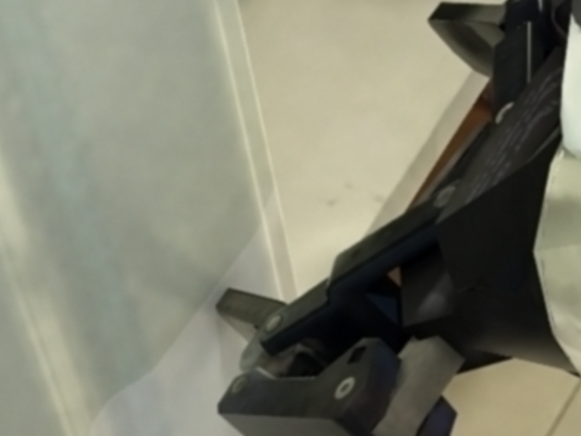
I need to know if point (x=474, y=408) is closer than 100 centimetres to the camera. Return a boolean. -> false
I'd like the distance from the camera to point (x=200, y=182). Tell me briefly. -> 78.5 centimetres, roughly.
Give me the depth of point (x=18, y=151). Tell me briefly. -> Looks like 70.6 centimetres.
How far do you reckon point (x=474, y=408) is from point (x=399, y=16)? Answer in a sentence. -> I get 48.2 centimetres.
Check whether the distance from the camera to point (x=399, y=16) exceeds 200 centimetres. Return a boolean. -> false
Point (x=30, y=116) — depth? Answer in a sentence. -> It's about 70.0 centimetres away.
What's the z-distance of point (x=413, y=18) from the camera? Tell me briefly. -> Roughly 105.8 centimetres from the viewpoint.
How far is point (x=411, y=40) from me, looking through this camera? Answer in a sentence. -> Its depth is about 105.4 centimetres.
